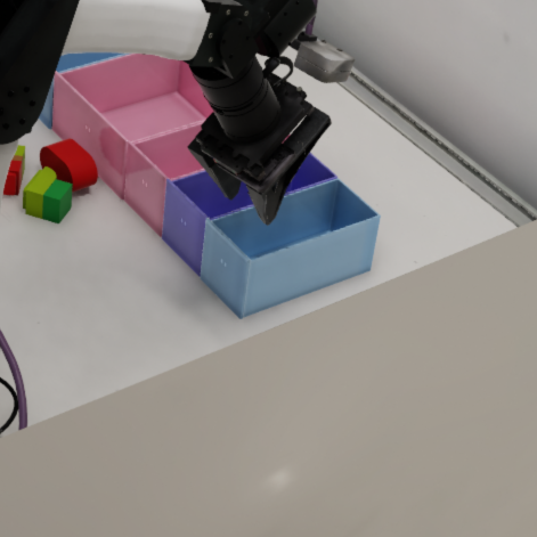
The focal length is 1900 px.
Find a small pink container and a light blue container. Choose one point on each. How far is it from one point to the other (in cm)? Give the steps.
Small pink container: at (159, 153), depth ≈ 201.7 cm
Light blue container: at (338, 221), depth ≈ 200.2 cm
Offset in the image plane ≈ 20.4 cm
Depth offset = 201.7 - 200.2 = 1.5 cm
Distance = sqrt(offset in the image plane^2 + depth offset^2) = sqrt(20.4^2 + 1.5^2) = 20.5 cm
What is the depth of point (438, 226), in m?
2.058
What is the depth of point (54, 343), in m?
1.836
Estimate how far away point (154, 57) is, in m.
2.145
